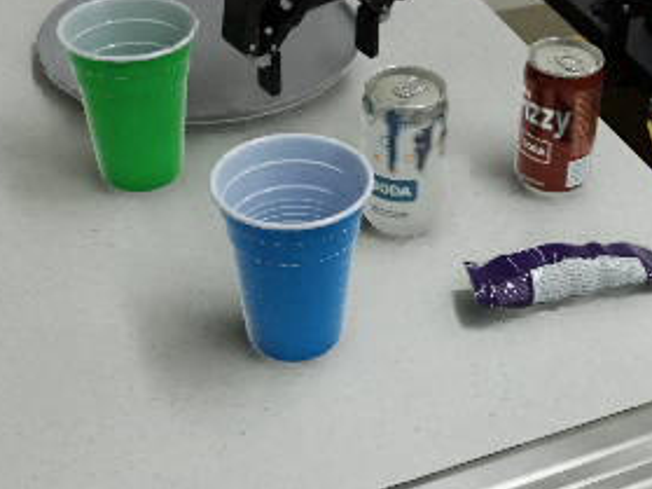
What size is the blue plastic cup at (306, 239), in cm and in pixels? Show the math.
Physical size ≈ 12.9 cm
Edges: (278, 133), (335, 343)
Apparent size = √((335 - 278)² + (343 - 133)²) = 218 px
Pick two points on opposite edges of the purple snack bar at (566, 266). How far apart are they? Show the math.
Physical size ≈ 3.6 cm
Edges: (562, 241), (572, 297)
Apparent size = √((572 - 562)² + (297 - 241)²) = 57 px
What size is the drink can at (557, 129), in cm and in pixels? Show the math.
Physical size ≈ 11.3 cm
Edges: (551, 196), (566, 37)
Apparent size = √((566 - 551)² + (196 - 37)²) = 160 px
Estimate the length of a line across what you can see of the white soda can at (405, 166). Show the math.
Physical size ≈ 11.5 cm
Edges: (405, 65), (405, 236)
Apparent size = 236 - 65 = 171 px
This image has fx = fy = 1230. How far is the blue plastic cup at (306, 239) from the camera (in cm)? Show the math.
Depth = focal length × physical size / apparent size = 1230 × 12.9 / 218 = 72.8 cm
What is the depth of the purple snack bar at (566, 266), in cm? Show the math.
Depth = focal length × physical size / apparent size = 1230 × 3.6 / 57 = 77.7 cm
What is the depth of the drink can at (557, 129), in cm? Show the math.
Depth = focal length × physical size / apparent size = 1230 × 11.3 / 160 = 86.9 cm
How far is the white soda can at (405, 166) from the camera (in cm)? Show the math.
Depth = focal length × physical size / apparent size = 1230 × 11.5 / 171 = 82.7 cm
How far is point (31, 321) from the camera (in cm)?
74.5
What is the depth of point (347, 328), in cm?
75.9
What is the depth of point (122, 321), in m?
0.751
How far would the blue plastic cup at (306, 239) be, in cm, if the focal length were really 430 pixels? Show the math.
Depth = focal length × physical size / apparent size = 430 × 12.9 / 218 = 25.4 cm
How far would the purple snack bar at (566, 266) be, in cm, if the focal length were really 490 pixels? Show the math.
Depth = focal length × physical size / apparent size = 490 × 3.6 / 57 = 30.9 cm
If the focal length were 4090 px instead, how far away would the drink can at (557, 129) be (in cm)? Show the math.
Depth = focal length × physical size / apparent size = 4090 × 11.3 / 160 = 288.9 cm
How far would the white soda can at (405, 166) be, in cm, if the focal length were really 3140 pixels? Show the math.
Depth = focal length × physical size / apparent size = 3140 × 11.5 / 171 = 211.2 cm
